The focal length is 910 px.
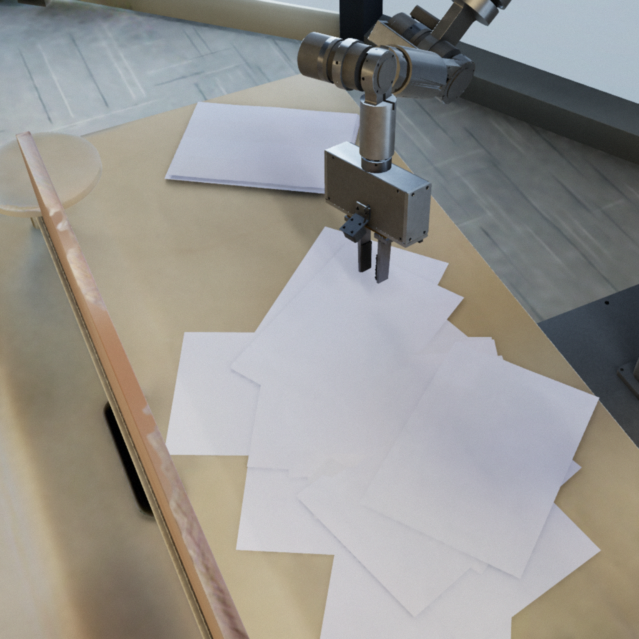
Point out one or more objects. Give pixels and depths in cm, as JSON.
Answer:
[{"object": "white paper sheet", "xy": [517, 439], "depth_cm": 118.2}]

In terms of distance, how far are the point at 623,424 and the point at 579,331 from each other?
0.724 feet

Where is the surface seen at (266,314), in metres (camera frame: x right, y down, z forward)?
(-0.078, -0.008, 1.346)

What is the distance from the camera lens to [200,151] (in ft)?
5.205

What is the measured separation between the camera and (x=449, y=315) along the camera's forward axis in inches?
52.40

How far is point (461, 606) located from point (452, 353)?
37.1 centimetres

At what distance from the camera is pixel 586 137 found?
2.771 m

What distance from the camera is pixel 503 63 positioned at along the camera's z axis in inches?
114.92

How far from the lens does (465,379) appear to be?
124.9 centimetres

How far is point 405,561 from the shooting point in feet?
3.532

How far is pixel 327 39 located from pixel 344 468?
54.7 centimetres

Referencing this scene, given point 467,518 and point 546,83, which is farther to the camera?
point 546,83

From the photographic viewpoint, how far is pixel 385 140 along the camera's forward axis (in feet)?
3.881

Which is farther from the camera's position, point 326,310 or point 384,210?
point 326,310

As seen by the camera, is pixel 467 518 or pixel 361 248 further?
pixel 361 248

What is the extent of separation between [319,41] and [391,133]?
0.485 ft

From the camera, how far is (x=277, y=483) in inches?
45.48

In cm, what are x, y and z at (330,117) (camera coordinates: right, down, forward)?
(2.0, -36.5, 164.2)
